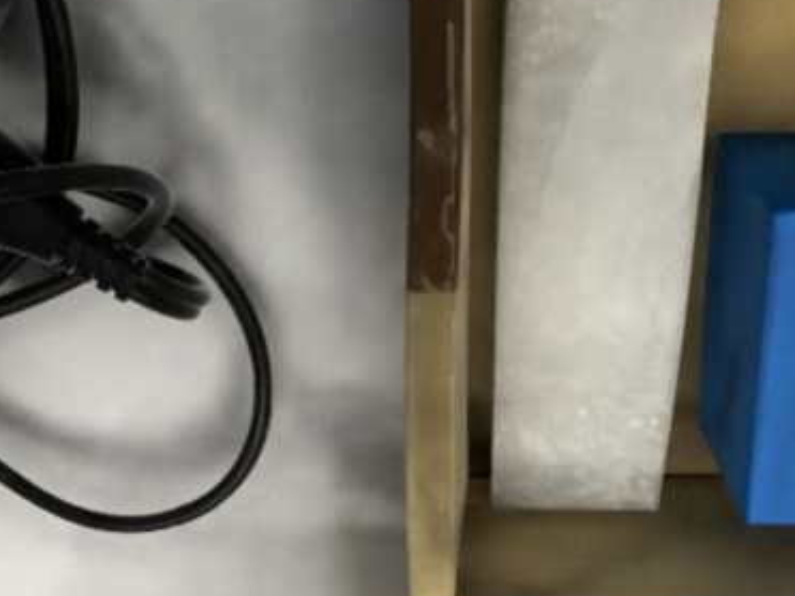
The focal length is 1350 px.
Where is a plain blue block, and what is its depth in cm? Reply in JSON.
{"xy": [783, 382], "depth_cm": 23.0}
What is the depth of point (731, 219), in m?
0.23
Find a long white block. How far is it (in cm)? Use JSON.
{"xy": [598, 382], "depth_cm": 25.1}
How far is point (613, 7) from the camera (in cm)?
21.6
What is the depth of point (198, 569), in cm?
29.5
